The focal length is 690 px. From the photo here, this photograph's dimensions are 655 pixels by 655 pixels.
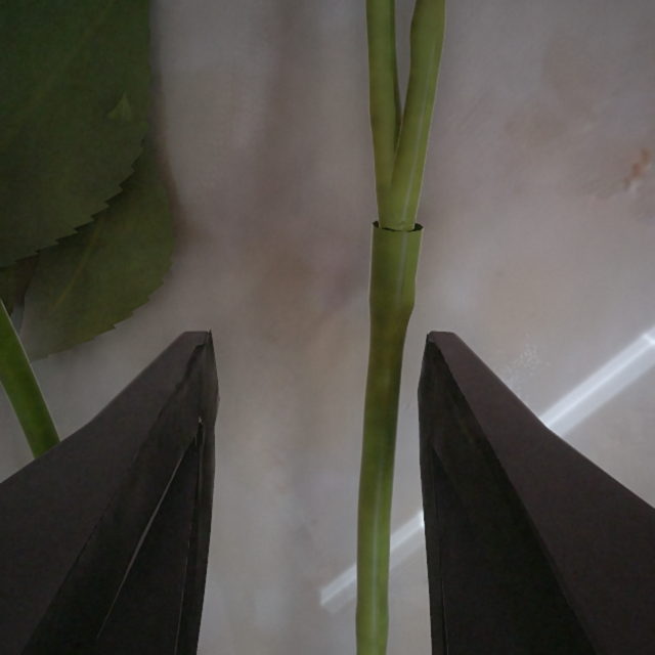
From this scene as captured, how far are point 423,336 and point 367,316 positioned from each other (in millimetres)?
12

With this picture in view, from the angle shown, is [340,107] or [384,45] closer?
[384,45]

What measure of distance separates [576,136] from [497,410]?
0.067 metres

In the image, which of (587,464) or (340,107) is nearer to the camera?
(587,464)

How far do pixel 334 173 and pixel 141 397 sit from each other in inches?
2.41

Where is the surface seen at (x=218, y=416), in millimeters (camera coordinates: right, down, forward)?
(-22, 18, 142)

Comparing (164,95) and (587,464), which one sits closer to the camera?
(587,464)

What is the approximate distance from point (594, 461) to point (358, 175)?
0.077 metres

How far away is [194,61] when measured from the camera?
119 mm

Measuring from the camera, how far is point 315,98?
0.396 feet

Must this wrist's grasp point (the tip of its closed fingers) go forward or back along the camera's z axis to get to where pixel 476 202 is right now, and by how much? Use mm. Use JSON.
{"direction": "forward", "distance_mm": 18}

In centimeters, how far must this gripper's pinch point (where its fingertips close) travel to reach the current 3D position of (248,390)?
3.5

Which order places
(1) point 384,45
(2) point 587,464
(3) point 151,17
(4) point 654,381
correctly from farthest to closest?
1. (4) point 654,381
2. (3) point 151,17
3. (1) point 384,45
4. (2) point 587,464

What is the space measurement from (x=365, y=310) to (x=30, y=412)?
6.3 centimetres

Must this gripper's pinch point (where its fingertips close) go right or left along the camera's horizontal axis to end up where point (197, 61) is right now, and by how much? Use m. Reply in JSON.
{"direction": "left", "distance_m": 0.021}

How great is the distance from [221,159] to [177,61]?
0.058 feet

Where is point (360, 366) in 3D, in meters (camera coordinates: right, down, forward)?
(0.007, 0.008, 0.138)

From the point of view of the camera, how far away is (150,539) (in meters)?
0.093

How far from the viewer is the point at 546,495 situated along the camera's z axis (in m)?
0.062

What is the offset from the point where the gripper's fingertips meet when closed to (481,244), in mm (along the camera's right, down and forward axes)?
(30, -22, 21)

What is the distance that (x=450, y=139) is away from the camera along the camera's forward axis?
0.123 meters

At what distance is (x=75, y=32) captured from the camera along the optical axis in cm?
10.7

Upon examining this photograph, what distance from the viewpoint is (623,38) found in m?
0.117

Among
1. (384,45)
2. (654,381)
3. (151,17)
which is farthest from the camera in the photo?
(654,381)

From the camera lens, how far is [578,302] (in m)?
0.133

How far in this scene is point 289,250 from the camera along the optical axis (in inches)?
5.11

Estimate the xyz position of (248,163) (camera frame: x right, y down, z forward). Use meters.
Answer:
(-0.014, -0.029, 0.124)
